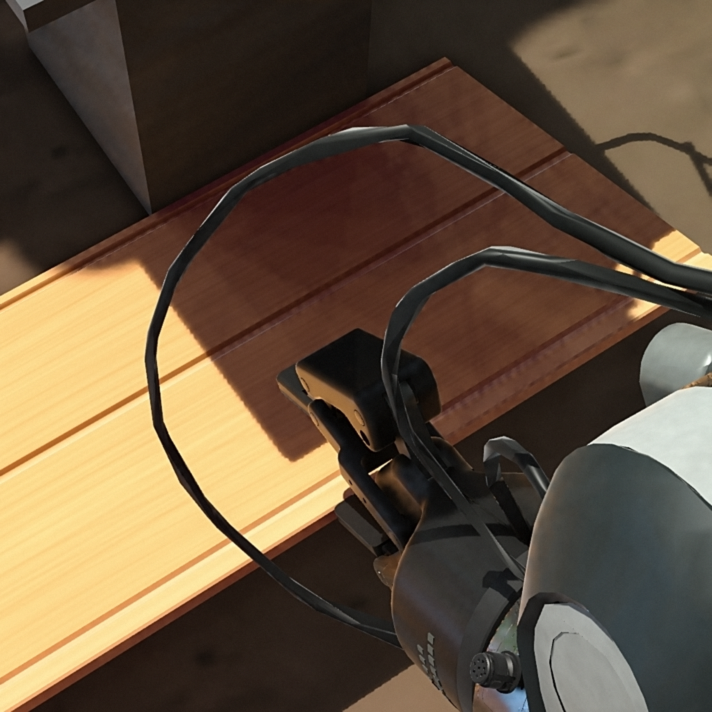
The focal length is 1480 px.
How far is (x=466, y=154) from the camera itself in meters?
0.339

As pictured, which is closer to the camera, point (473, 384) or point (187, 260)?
point (187, 260)

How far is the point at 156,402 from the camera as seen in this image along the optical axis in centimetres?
46.4

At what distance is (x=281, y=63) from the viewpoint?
0.706 m

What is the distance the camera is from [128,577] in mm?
594

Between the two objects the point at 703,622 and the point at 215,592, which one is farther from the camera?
the point at 215,592

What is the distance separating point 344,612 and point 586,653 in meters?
0.239

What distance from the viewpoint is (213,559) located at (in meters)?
0.594

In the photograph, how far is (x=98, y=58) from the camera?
2.208ft

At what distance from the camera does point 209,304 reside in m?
0.693

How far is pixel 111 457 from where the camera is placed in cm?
63.8

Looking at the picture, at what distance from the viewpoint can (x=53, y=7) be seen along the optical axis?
1.651ft

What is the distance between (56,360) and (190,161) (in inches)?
4.76

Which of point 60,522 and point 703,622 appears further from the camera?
point 60,522

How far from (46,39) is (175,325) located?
6.84 inches

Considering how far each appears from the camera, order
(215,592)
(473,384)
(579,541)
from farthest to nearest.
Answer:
1. (473,384)
2. (215,592)
3. (579,541)

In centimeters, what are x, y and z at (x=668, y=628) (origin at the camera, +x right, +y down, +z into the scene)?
(5.7, 4.9, 26.9)

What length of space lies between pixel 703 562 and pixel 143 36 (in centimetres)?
42.8

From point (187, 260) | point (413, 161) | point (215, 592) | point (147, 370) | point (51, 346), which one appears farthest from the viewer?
point (413, 161)

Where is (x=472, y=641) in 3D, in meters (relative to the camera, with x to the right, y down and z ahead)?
(0.033, 0.082, 0.424)

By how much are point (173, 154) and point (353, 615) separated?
281 mm

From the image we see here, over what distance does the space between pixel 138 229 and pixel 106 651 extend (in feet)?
0.793

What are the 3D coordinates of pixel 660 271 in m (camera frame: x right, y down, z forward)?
(0.068, -0.019, 0.328)
